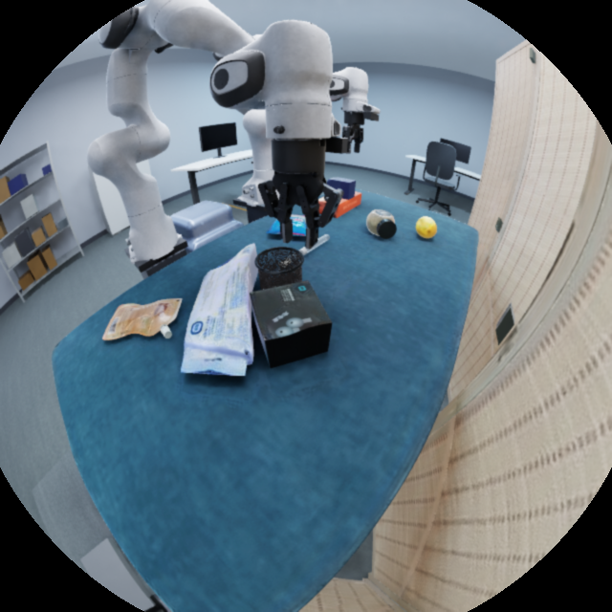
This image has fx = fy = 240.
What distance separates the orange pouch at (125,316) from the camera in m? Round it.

0.40

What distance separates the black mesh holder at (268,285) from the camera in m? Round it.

0.43

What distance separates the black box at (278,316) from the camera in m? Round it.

0.34

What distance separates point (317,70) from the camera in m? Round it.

0.18

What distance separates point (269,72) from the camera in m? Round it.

0.18

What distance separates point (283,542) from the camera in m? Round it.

0.17

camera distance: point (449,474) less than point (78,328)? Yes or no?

yes

